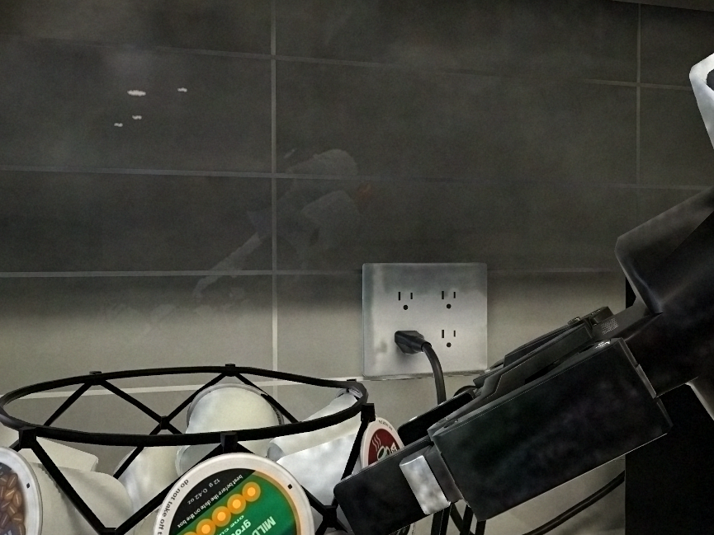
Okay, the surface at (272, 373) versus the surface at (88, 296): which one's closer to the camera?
The surface at (272, 373).
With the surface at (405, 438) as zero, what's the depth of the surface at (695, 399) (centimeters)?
28.9 cm.
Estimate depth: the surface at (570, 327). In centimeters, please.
27.1 cm.
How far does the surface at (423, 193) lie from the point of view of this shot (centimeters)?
74.8 cm.
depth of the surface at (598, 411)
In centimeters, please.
19.4 cm.
